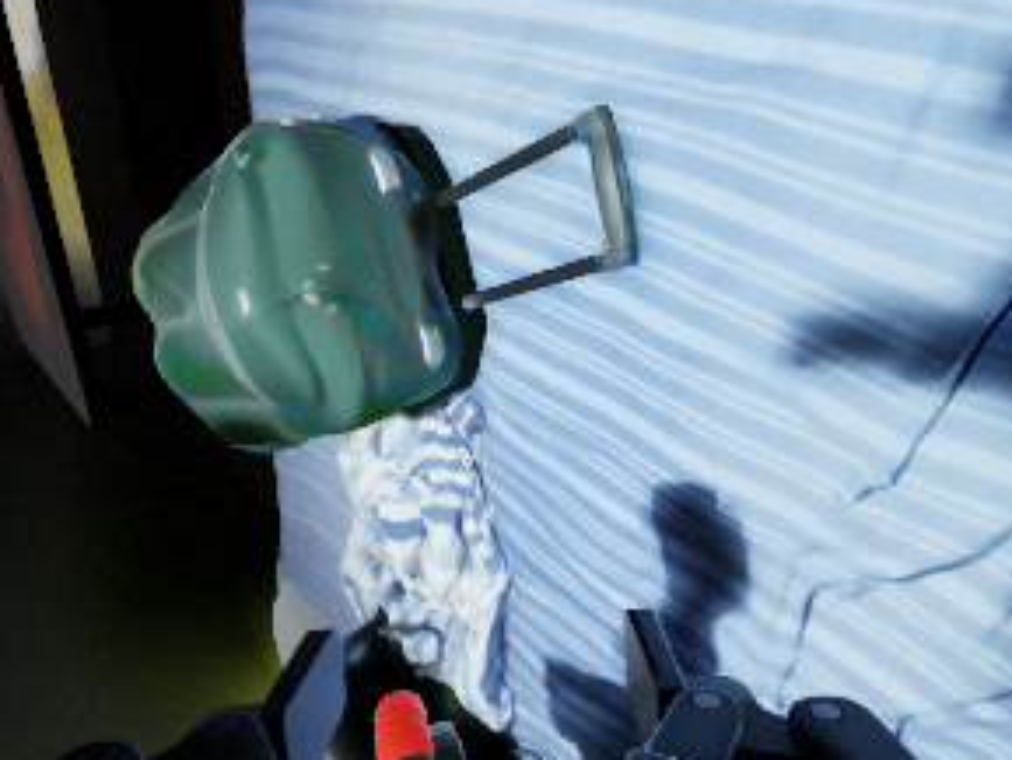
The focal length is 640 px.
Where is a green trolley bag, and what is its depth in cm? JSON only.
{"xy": [306, 232], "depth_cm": 57.3}
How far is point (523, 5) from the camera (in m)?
0.531
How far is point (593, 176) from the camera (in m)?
0.509
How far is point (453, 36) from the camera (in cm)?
59.5
